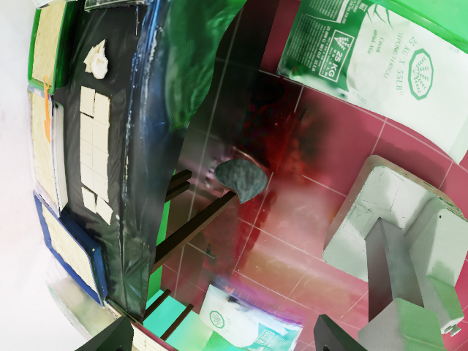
Distance the end effector must still advance to draw even with point (x=96, y=101)? Give it in cm. Answer: 31.6 cm.
Distance the end effector must still advance to draw even with point (x=405, y=341)? Give it in cm. Answer: 9.9 cm.
Distance the end effector must still advance to draw even with point (x=101, y=121)? Give it in cm. Answer: 31.2 cm.
Which way must you shift to be aligned with point (x=96, y=101): left or right? Answer: Left.
